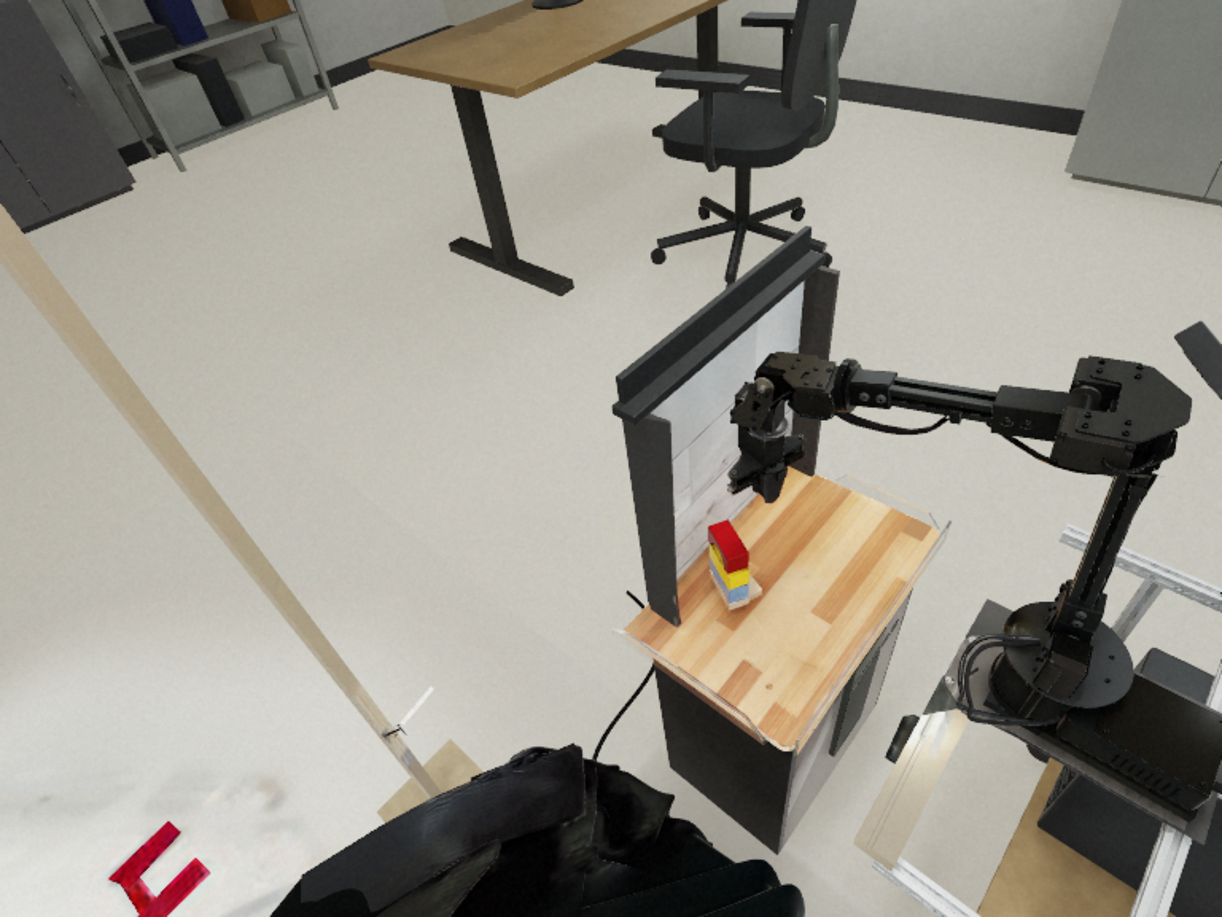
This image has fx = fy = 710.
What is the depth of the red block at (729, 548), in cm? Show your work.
Physical size ≈ 6.6 cm
Endpoints: (715, 523), (741, 569)
Size in pixels = sqrt((741 - 715)^2 + (569 - 523)^2) = 53 px
Distance from the camera = focal length * physical size / size in pixels = 710 * 6.6 / 53 = 88.4 cm
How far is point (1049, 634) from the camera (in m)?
0.716
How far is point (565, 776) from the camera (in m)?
0.800
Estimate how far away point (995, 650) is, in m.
0.809
